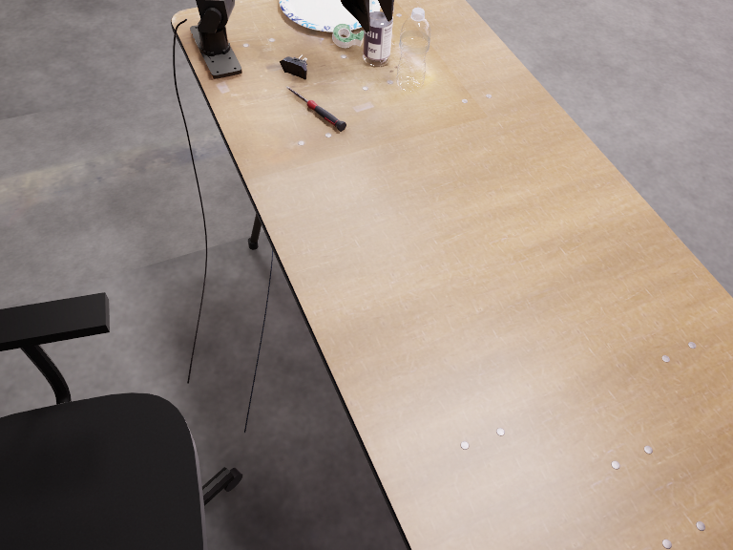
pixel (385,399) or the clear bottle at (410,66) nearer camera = pixel (385,399)
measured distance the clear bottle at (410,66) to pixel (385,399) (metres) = 0.77
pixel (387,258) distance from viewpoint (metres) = 1.19
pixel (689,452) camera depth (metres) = 0.99
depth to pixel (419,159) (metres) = 1.35
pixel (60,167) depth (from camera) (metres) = 2.30
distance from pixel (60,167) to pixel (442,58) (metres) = 1.46
